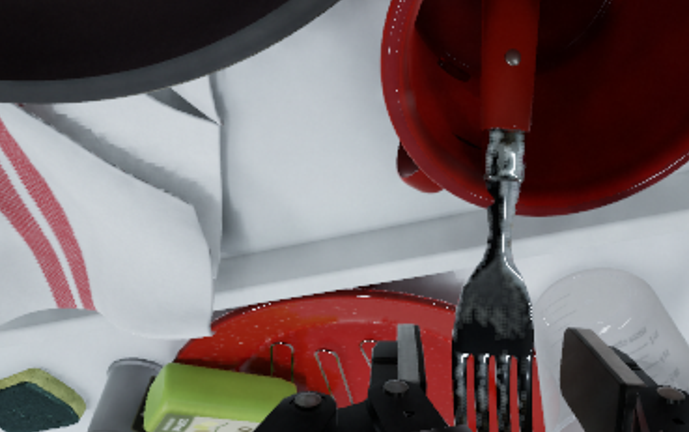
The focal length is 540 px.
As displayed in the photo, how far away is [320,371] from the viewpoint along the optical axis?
361 millimetres

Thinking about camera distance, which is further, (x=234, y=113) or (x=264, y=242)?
(x=264, y=242)

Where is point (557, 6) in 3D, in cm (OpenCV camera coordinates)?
(7.8, -7.6, 19.3)

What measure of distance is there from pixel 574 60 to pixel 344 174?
108 mm

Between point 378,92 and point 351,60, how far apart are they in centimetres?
1.7

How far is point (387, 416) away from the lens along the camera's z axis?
0.345 ft

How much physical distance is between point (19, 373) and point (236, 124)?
27.4cm

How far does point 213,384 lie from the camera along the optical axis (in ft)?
1.066

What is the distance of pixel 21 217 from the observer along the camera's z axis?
0.819ft

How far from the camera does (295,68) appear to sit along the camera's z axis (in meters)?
0.219

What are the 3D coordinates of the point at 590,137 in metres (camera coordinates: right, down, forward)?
(0.078, -0.025, 0.166)

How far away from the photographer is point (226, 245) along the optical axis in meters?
0.288

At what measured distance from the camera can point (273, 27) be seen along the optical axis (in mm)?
148

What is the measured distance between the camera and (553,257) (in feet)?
0.930

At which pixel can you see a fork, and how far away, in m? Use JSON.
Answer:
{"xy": [512, 15], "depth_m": 0.153}

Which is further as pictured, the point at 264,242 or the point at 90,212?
the point at 264,242

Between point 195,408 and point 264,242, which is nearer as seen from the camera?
point 264,242

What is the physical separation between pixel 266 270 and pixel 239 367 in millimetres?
110

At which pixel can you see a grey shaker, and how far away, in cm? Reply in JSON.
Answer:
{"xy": [126, 389], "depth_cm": 35.5}
